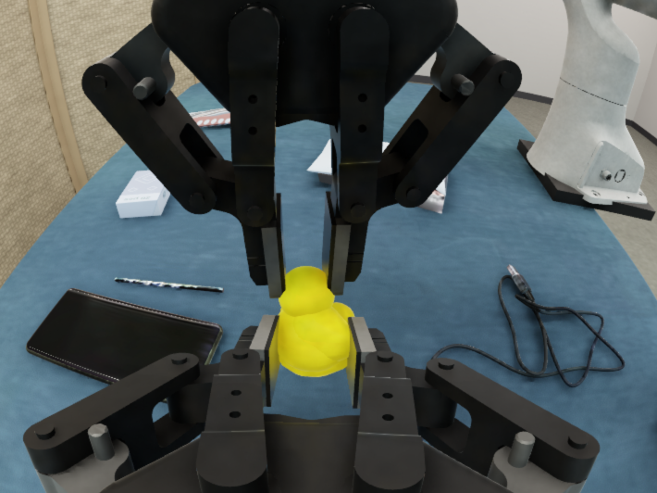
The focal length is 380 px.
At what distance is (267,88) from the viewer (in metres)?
0.092

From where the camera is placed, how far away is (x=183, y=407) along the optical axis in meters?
0.101

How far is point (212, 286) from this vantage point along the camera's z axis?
0.323 meters

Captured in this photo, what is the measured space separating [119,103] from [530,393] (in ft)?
0.997

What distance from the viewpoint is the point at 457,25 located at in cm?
9.5

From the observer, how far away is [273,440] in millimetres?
73

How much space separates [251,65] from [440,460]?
98 millimetres

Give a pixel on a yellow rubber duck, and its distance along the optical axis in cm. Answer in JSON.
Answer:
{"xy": [322, 322], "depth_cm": 14.3}

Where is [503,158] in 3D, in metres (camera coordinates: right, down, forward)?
(0.283, -0.145, 0.566)

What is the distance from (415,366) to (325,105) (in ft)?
0.721

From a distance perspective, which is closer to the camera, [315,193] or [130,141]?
[130,141]

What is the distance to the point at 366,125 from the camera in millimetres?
101

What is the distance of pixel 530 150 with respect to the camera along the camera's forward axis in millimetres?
537

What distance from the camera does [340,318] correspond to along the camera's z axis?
149 mm

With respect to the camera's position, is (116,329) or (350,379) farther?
(116,329)

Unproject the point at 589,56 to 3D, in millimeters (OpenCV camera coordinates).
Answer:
(342, -253, 380)

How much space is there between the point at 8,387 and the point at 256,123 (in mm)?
307

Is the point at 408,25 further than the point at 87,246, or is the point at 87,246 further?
the point at 87,246

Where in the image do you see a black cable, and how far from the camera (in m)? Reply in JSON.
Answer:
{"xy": [526, 290], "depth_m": 0.318}
